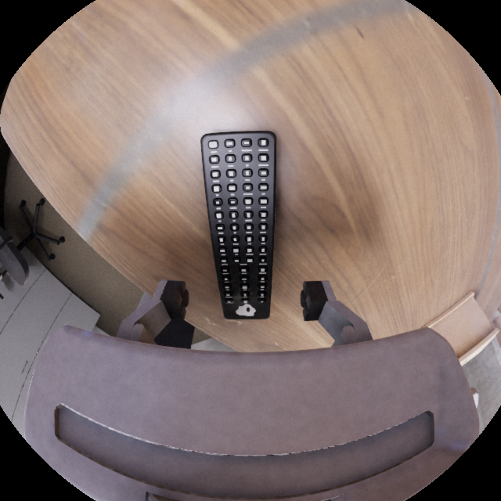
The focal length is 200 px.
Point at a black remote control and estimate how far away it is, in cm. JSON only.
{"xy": [241, 171], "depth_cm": 11.5}
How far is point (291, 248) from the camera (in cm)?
17.0
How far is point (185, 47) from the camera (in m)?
0.077
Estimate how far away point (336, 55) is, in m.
0.079
